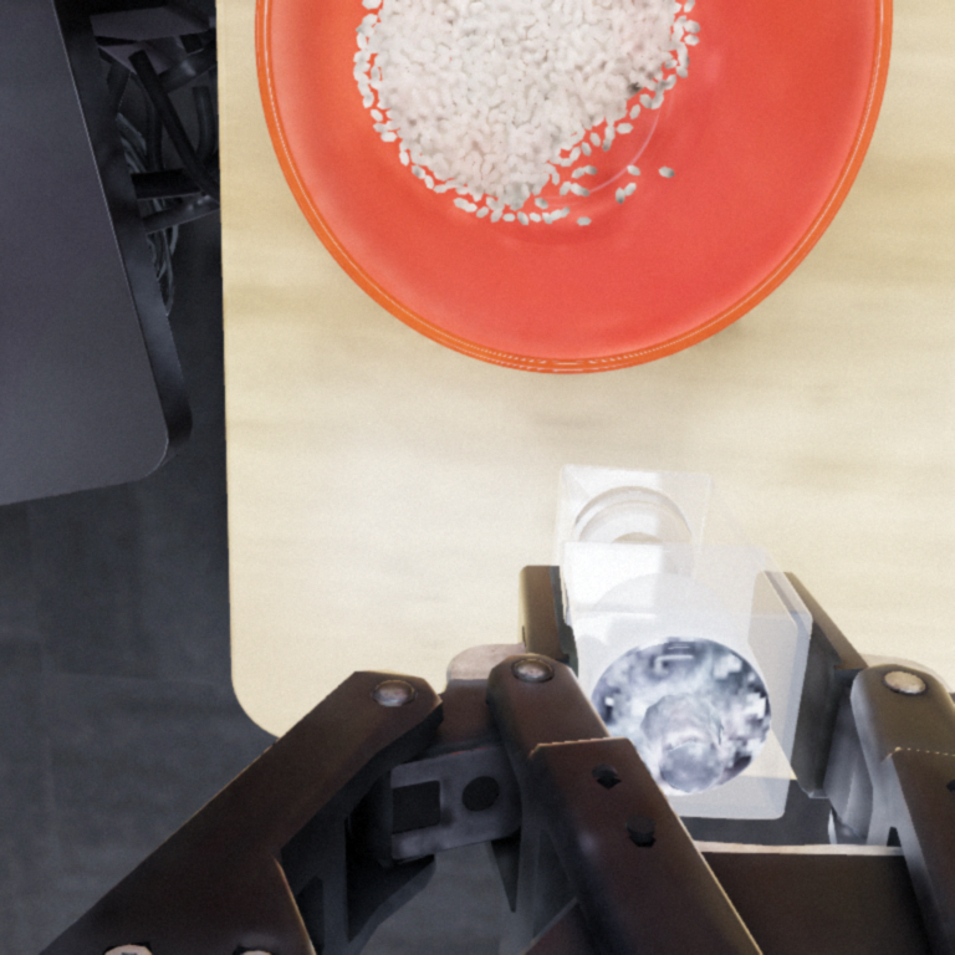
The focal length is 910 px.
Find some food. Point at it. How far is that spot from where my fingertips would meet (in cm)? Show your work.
Where the fingertips would meet: at (652, 614), depth ≈ 16.9 cm
Food: at (586, 64), depth ≈ 19.8 cm
Ahead = object depth − fingertip depth = 19.8 − 16.9 = 2.9 cm
Right of the fingertips ≈ -0.9 cm
Down from the fingertips ≈ -11.5 cm
Distance = √(ahead² + right² + down²) = √(2.9² + (-0.9)² + (-11.5)²) = 11.9 cm
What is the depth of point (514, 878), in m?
0.12
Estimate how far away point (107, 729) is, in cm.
119.2
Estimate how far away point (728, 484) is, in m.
0.24
